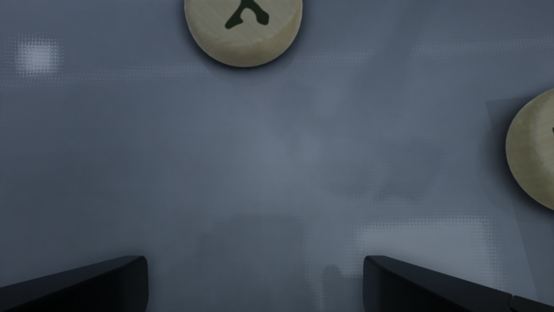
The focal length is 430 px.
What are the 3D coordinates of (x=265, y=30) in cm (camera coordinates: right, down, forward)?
(-0.3, -3.6, 12.4)

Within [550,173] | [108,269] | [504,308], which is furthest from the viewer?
[550,173]

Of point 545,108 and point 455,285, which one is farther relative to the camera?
point 545,108

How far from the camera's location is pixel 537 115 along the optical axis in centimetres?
11.5

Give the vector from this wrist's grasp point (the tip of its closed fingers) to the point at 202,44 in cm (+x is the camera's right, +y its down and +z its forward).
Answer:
(-1.8, -6.0, 3.9)

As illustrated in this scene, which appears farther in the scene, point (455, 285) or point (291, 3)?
point (291, 3)

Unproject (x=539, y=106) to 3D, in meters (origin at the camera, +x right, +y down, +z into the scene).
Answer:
(0.071, -0.013, 0.115)

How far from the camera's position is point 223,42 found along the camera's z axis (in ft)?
0.404

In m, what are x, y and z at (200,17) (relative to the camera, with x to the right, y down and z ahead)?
(-0.023, -0.040, 0.125)

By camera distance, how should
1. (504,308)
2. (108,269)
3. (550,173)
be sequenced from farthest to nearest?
(550,173) > (108,269) > (504,308)

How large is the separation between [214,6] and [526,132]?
3.71 inches

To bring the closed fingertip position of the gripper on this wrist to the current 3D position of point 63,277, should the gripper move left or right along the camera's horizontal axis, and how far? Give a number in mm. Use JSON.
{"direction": "left", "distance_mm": 29}

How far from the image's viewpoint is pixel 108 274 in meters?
0.070

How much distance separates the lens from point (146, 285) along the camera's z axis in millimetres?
88

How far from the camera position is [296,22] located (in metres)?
0.128

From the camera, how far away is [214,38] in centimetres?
12.3

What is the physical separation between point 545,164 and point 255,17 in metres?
0.089

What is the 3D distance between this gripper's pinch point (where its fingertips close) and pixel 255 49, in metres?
0.067

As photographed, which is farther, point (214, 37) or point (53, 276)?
point (214, 37)

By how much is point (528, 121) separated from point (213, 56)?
9.2 cm

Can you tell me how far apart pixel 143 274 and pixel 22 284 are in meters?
0.027

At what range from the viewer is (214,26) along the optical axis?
124 millimetres

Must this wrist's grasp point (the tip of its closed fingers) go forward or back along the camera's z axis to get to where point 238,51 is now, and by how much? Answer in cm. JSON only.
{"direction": "forward", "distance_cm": 3.5}

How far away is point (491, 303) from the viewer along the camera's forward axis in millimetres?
51

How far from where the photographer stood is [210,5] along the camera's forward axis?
12.6cm
